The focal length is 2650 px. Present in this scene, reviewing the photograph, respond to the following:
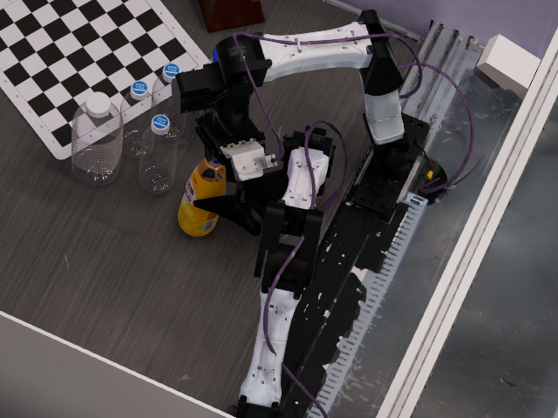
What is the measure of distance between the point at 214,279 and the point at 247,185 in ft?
0.638

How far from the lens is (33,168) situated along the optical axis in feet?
15.012

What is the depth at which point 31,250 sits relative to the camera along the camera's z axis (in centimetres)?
450.4

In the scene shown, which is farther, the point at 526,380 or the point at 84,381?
the point at 526,380

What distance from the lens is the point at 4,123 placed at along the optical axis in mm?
4612

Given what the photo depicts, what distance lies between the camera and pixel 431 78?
4.721m

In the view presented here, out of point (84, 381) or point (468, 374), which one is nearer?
point (84, 381)

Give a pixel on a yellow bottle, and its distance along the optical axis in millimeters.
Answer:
(207,185), 4396 millimeters

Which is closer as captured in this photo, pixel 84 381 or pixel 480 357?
pixel 84 381

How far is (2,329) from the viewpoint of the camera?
136.31 inches

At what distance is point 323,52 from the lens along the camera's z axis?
4.158 metres

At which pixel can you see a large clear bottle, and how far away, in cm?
(91, 153), 446.4 cm

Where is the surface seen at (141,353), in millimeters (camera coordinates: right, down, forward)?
(-229, 241, 4431)

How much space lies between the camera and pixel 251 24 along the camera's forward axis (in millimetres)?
4739

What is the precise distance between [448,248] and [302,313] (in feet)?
0.933

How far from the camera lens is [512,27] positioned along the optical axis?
4.684 m

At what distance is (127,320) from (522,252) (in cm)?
69.2

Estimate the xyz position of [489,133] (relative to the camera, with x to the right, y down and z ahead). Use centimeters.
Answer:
(37.1, -13.3, 466.7)

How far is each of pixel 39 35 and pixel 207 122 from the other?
0.550 meters
